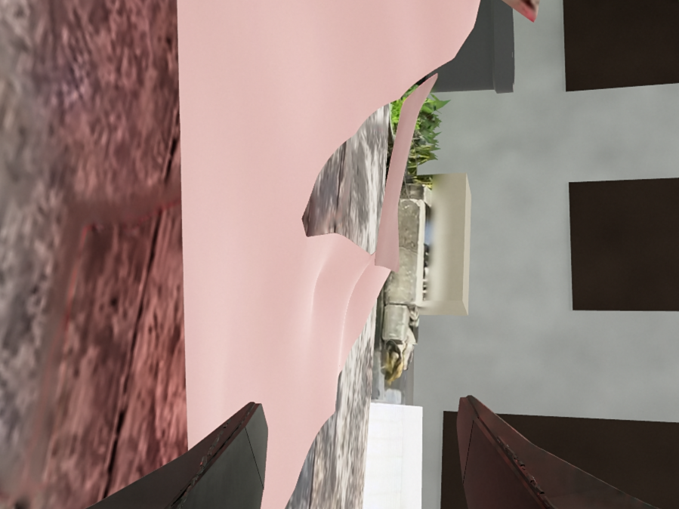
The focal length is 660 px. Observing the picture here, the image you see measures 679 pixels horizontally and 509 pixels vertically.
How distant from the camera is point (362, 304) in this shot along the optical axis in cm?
45.7

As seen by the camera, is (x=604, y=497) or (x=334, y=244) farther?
(x=334, y=244)

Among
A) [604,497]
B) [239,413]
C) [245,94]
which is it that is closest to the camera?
[604,497]

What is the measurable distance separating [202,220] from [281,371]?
0.378 ft

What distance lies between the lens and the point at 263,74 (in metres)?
0.23

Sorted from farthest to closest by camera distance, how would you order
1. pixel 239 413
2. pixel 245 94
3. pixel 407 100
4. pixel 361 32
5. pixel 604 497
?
pixel 407 100
pixel 361 32
pixel 245 94
pixel 239 413
pixel 604 497

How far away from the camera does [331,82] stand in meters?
0.27

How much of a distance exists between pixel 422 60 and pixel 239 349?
0.19 m

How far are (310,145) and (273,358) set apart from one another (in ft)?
0.28

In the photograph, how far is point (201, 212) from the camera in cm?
17.8

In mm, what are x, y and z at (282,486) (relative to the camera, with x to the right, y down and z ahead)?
(-26, 106, 300)

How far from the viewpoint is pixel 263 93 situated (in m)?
0.23

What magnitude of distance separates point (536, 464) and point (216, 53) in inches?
5.68

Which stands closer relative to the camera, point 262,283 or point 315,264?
point 262,283

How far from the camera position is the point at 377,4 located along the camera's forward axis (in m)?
0.30

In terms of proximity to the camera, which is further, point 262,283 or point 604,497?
point 262,283

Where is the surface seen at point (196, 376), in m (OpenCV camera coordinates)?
(-0.037, 0.032, 0.173)

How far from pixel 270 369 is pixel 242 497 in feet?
0.46

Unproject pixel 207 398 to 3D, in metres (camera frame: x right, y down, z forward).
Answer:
(-0.037, 0.040, 0.184)

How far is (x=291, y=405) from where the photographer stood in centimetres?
30.0

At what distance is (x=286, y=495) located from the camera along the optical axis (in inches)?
12.14

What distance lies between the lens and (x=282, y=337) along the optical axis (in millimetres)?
270

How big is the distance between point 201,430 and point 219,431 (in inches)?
2.24
